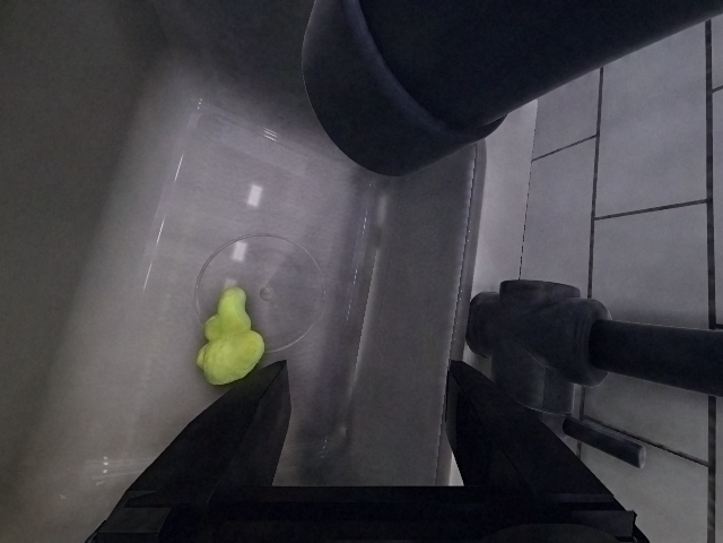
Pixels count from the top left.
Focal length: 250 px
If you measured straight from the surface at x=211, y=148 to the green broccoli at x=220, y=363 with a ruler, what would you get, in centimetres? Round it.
The segment joining the surface at x=211, y=148 and the green broccoli at x=220, y=363 has a length of 11 cm.
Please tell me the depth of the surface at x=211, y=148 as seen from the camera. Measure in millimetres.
The surface at x=211, y=148 lies at roughly 134 mm from the camera.
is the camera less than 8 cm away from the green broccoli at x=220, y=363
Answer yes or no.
no
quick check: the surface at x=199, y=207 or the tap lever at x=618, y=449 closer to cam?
Measured from the camera, the closer of the surface at x=199, y=207 and the tap lever at x=618, y=449 is the tap lever at x=618, y=449.
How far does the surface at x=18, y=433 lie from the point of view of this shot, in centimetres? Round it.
Looking through the camera, the surface at x=18, y=433 is about 9 cm away.
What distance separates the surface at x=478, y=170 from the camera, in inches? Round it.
The distance between the lens and the surface at x=478, y=170 is 5 in.
